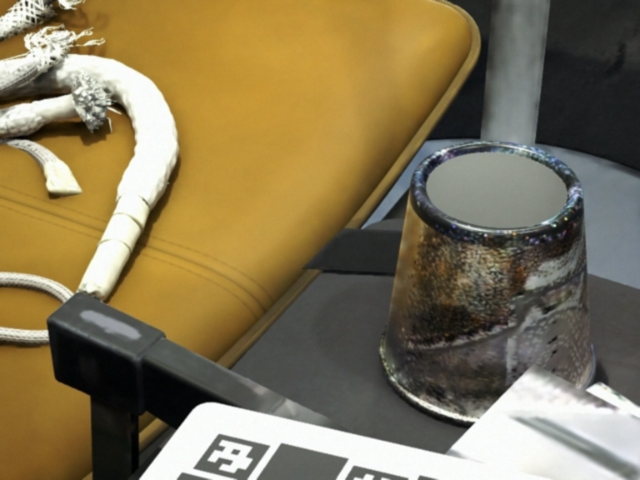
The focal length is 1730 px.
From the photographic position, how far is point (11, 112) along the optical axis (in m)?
0.792

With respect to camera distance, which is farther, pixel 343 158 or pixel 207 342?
pixel 343 158

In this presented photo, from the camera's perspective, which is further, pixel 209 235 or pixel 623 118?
pixel 623 118

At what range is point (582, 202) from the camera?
52.8cm

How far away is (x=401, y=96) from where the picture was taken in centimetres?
81.4

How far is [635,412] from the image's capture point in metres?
0.482

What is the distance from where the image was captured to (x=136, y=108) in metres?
0.793

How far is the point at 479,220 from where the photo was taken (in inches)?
20.52

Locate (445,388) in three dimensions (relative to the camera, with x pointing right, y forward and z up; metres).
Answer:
(0.039, 0.543, -0.047)

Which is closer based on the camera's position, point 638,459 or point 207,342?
point 638,459

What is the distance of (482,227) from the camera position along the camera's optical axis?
51.4 cm

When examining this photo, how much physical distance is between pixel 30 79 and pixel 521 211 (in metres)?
0.347

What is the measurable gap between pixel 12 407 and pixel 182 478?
0.184 m

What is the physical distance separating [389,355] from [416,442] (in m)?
0.035

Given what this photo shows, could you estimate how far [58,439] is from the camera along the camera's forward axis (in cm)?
61.8

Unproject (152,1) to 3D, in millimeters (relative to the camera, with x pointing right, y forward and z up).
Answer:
(-85, 877, 121)

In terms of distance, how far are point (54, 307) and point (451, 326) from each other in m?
0.216
